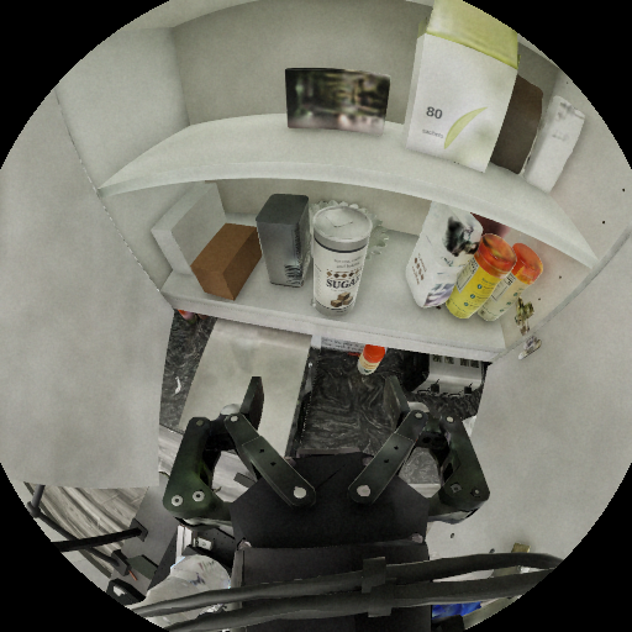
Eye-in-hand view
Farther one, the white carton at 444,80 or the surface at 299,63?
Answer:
surface at 299,63
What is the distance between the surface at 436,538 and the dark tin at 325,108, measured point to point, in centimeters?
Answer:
68.1
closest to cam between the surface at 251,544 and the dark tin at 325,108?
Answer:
surface at 251,544
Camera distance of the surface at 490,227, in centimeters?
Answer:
34.7
